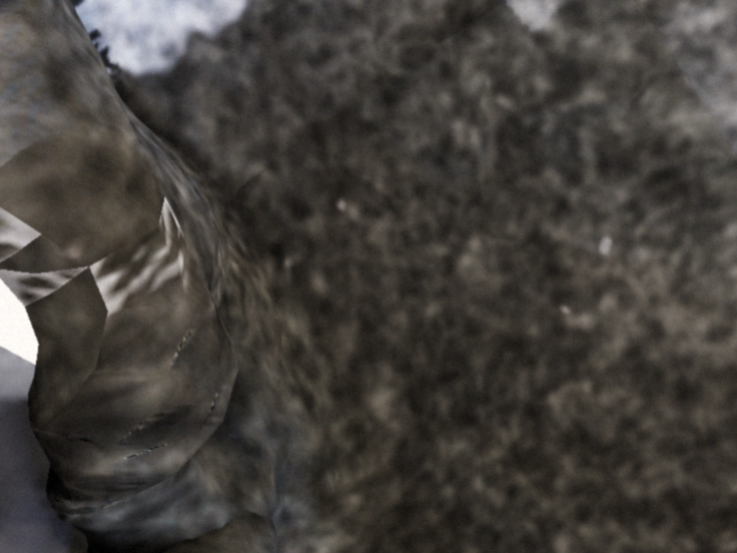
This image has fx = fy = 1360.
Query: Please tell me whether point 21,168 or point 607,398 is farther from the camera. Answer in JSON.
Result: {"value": "point 607,398"}
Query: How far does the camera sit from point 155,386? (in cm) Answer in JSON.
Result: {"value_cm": 5.9}
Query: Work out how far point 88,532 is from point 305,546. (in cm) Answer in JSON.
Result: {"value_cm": 1.5}
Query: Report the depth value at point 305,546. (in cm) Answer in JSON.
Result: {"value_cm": 8.3}
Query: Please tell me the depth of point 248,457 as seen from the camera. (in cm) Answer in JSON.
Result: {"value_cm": 8.0}
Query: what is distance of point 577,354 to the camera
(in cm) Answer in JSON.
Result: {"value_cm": 8.3}
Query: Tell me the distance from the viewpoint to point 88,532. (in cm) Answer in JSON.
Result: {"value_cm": 7.5}
